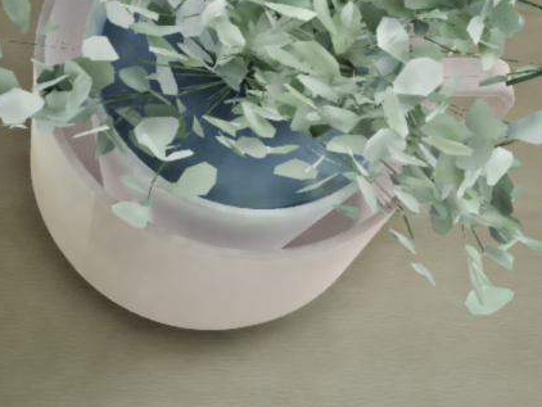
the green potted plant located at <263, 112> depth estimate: 0.435 m
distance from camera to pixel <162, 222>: 0.504 m
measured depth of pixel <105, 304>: 0.547 m
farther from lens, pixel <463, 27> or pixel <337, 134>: pixel <337, 134>
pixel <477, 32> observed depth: 0.395 m
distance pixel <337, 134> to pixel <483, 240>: 0.113 m
